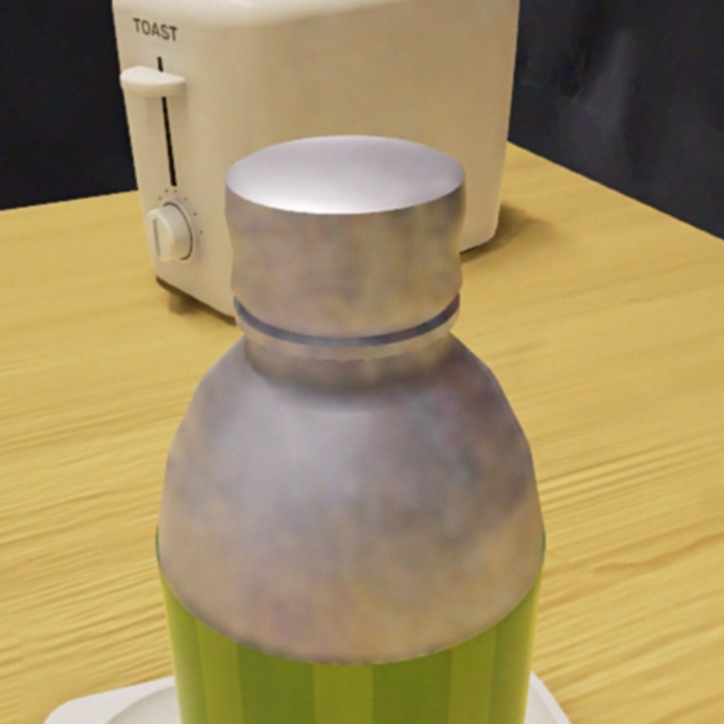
From the lens, the spot at (405, 298) is about 4.7 inches away.
Measured from the camera, the spot at (28, 637) is 12.0 inches away.
The spot at (440, 323) lies at a distance from the spot at (39, 228) of about 21.8 inches.
Checking the spot at (39, 228) against the spot at (440, 323), the farther from the camera turns out to be the spot at (39, 228).
A straight line from the spot at (274, 374) to the spot at (532, 572) would be 1.9 inches long.
